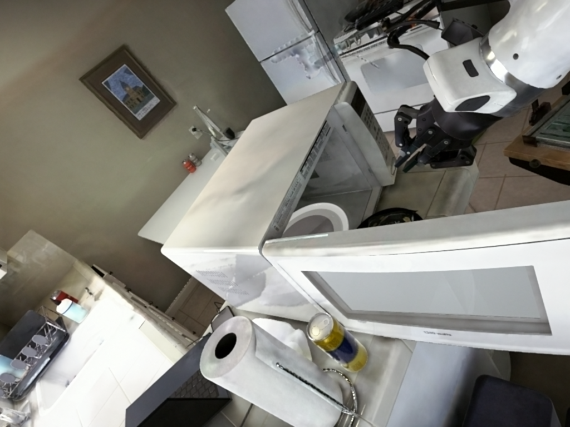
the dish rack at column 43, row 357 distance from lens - 151 cm
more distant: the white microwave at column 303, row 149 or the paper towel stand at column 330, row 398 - The white microwave
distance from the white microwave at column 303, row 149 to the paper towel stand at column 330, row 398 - 47 cm
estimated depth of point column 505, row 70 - 31 cm
